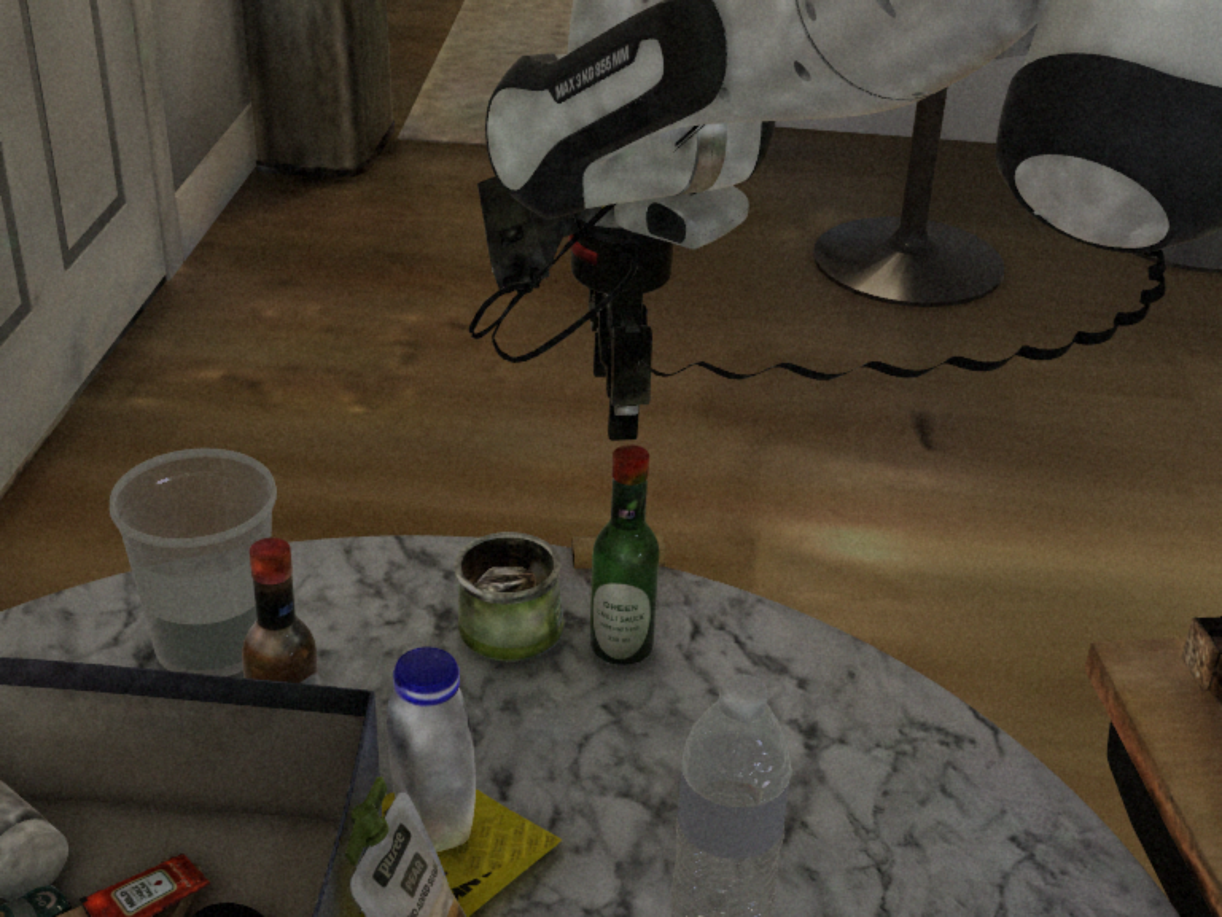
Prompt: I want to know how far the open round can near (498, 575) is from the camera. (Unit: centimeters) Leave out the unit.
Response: 124.3

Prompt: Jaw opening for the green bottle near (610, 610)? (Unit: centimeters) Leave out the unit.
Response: 4.8

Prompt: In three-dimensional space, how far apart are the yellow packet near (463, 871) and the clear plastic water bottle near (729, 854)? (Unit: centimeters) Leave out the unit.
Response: 19.7

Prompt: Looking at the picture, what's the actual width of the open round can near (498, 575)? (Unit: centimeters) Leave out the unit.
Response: 7.6

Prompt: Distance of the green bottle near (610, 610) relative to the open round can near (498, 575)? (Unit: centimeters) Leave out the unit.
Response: 9.4

